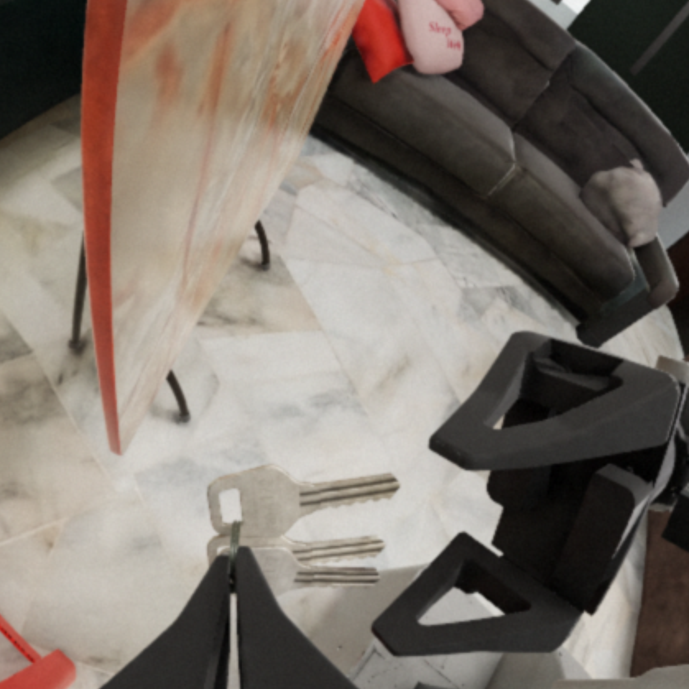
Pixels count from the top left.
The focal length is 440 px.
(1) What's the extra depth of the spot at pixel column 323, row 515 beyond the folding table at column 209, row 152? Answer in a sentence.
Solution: The camera's distance to the spot at pixel column 323, row 515 is greater than its distance to the folding table at column 209, row 152 by 22.6 inches.
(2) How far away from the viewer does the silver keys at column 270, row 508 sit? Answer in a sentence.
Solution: The silver keys at column 270, row 508 appear at a camera distance of 4.2 inches.
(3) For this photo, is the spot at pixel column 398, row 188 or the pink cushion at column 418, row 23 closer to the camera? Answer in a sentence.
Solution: Depth-wise, of the spot at pixel column 398, row 188 and the pink cushion at column 418, row 23, the nearer is the pink cushion at column 418, row 23.
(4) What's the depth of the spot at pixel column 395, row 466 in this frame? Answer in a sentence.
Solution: The depth at the spot at pixel column 395, row 466 is 41.5 inches.
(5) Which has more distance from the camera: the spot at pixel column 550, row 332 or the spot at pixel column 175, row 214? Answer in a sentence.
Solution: Of the two, the spot at pixel column 175, row 214 and the spot at pixel column 550, row 332, the farther is the spot at pixel column 550, row 332.
